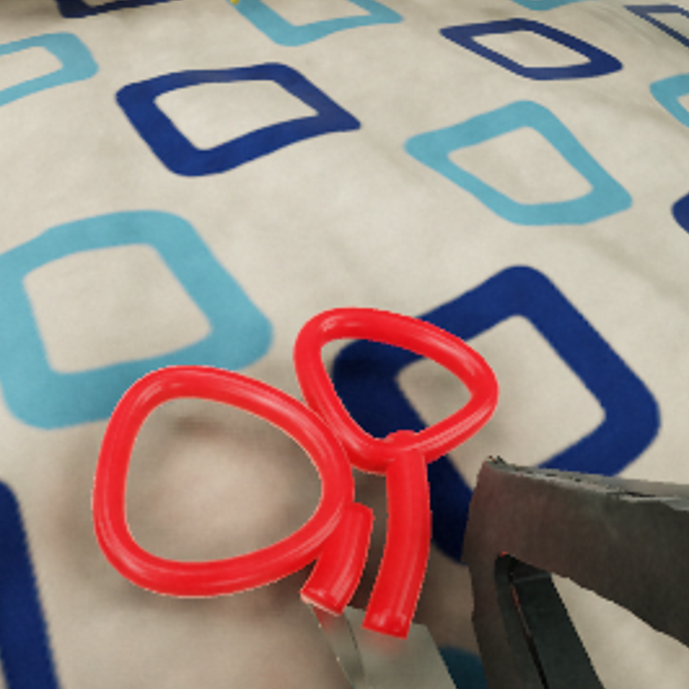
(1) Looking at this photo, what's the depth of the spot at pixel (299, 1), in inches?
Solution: ~8.0 in
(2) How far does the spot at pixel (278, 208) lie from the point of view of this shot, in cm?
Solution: ~13.4 cm
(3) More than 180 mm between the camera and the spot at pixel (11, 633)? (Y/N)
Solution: N
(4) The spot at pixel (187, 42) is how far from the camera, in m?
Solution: ~0.178 m
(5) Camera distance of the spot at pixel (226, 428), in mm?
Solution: ~102 mm
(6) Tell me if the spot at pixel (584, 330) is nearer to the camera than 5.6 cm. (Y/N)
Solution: N
